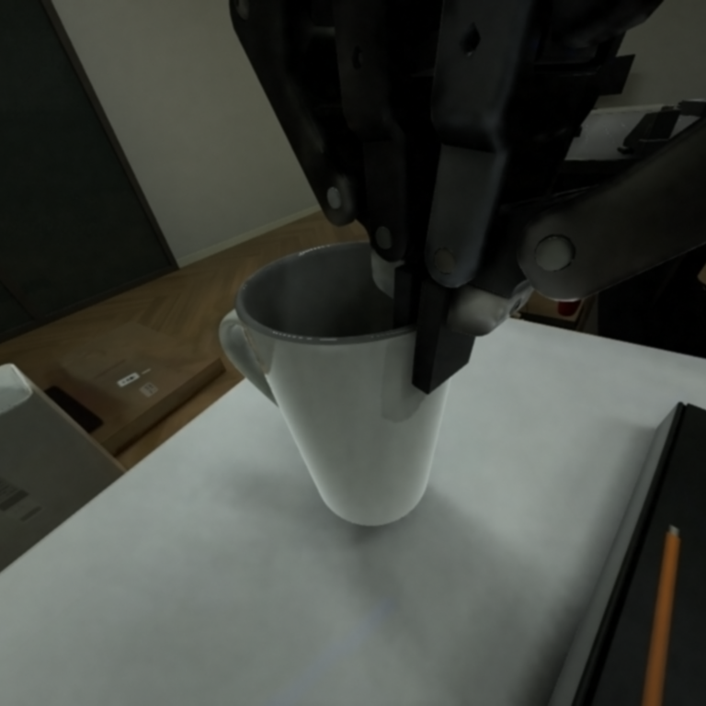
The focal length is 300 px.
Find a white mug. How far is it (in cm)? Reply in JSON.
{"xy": [321, 324], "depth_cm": 15.9}
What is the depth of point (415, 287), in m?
0.074
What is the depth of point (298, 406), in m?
0.102
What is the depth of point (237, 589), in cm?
17.1
